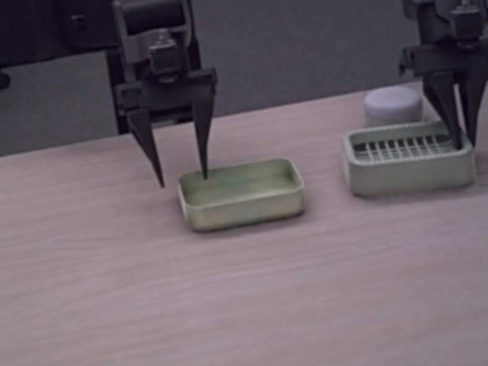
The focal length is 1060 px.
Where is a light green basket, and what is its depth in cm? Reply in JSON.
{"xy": [400, 171], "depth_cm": 102.1}
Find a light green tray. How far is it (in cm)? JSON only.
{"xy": [208, 200], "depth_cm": 107.4}
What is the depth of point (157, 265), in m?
0.97
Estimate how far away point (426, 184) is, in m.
1.02
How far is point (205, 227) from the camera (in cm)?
101.0
